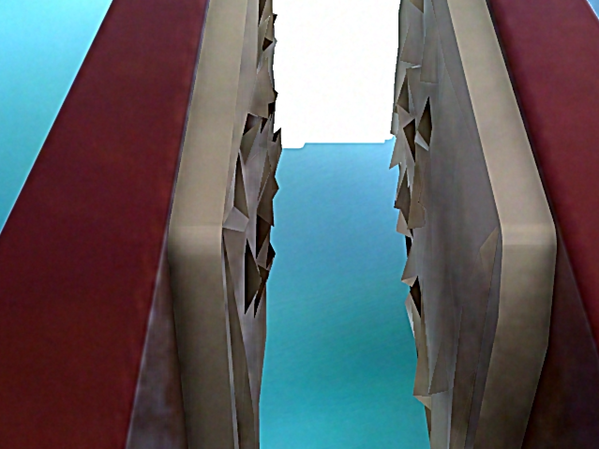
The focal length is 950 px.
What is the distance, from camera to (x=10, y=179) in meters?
0.20

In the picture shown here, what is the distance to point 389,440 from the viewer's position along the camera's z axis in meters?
0.26

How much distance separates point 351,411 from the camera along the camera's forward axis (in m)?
0.25

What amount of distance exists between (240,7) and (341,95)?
2.6 cm

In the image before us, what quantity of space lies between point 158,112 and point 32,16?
153mm

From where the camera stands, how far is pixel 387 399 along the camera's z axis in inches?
9.85

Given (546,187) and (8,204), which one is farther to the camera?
(8,204)

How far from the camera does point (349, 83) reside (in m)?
0.07

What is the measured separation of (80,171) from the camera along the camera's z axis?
36 mm

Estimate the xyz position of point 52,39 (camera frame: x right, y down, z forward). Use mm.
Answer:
(-48, -36, 184)

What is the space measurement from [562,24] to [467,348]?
0.02 m

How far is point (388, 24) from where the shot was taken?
2.70 inches

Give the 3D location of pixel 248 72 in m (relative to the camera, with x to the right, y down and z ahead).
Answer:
(-0.002, -0.007, 0.045)

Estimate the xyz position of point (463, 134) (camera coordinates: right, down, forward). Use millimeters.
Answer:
(7, -4, 41)

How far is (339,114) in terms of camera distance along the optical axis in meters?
0.07

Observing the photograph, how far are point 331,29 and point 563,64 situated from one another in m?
0.03

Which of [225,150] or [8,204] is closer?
[225,150]

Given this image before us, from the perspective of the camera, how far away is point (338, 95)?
7.3 cm
